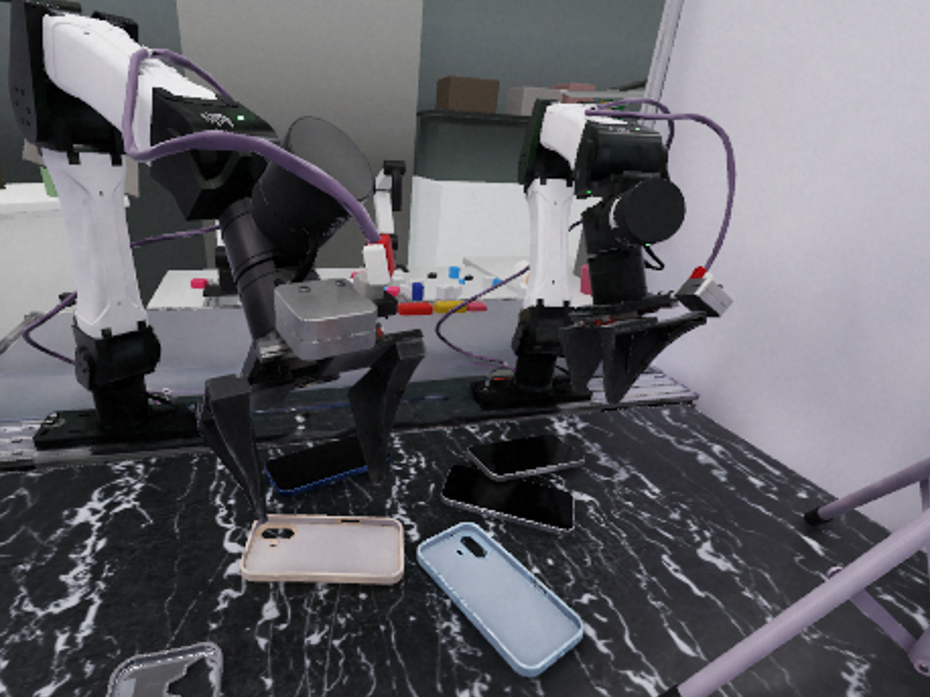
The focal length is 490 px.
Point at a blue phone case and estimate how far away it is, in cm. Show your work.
Pixel: (518, 628)
Edges: (437, 534), (560, 657)
Size in pixels = √((560 − 437)² + (657 − 534)²) = 174 px
Actual size ≈ 15.5 cm
Distance from the camera = focal length × actual size ÷ size in pixels = 490 × 15.5 ÷ 174 = 43.6 cm
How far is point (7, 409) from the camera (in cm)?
69.3
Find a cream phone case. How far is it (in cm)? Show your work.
Pixel: (380, 549)
Edges: (246, 546), (403, 551)
Size in pixels = √((403 − 246)² + (551 − 546)²) = 157 px
Actual size ≈ 15.5 cm
Distance from the camera = focal length × actual size ÷ size in pixels = 490 × 15.5 ÷ 157 = 48.4 cm
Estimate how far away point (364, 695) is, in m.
0.362
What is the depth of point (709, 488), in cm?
61.0
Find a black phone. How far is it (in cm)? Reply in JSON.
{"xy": [551, 452], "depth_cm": 64.4}
